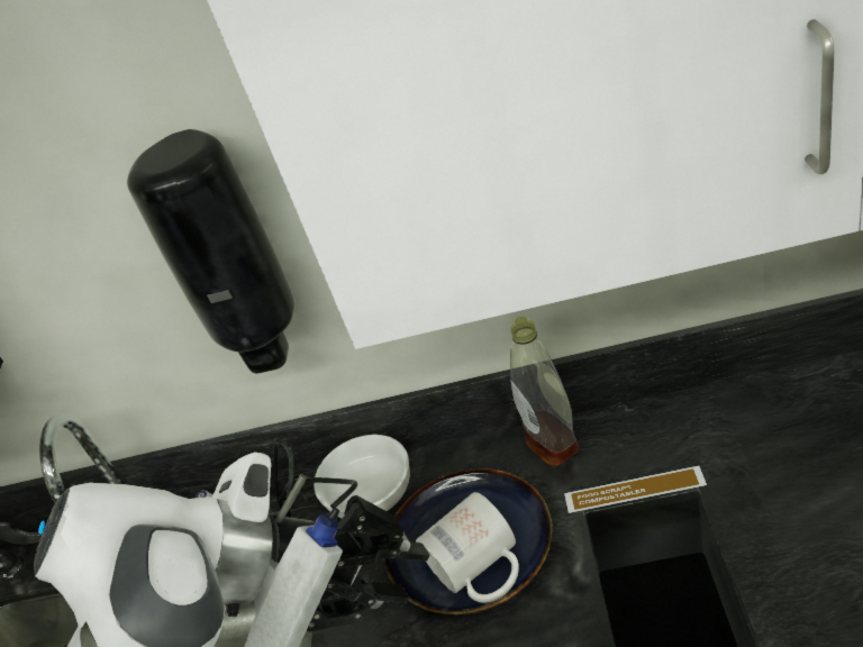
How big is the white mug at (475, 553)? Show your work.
Physical span ≈ 11.5 cm
Edge pixels: (445, 516), (507, 591)
Apparent span = √((507 − 445)² + (591 − 516)²) = 97 px
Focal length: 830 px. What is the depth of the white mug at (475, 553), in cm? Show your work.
Distance = focal length × physical span ÷ apparent span = 830 × 11.5 ÷ 97 = 98.4 cm
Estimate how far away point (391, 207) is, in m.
0.619
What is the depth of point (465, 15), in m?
0.534
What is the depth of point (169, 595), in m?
0.592
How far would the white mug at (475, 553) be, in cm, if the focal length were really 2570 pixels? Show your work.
Distance = focal length × physical span ÷ apparent span = 2570 × 11.5 ÷ 97 = 304.7 cm
